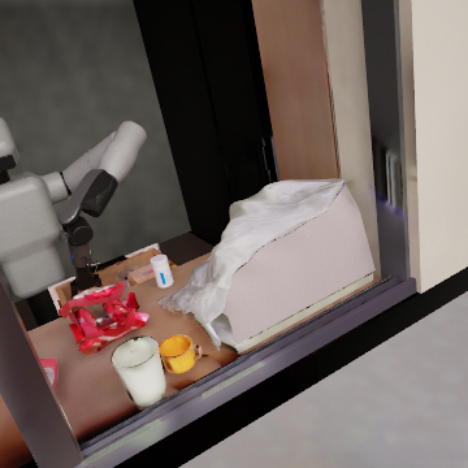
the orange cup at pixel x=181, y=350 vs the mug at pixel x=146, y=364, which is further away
orange cup
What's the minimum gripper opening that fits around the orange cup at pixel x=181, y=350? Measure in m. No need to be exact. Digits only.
0.07
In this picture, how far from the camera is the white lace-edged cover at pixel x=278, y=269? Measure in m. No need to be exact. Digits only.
0.81
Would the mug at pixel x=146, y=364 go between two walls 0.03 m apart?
no
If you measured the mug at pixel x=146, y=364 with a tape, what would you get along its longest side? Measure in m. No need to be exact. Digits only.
0.12
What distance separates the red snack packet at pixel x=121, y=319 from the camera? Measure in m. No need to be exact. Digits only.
0.95
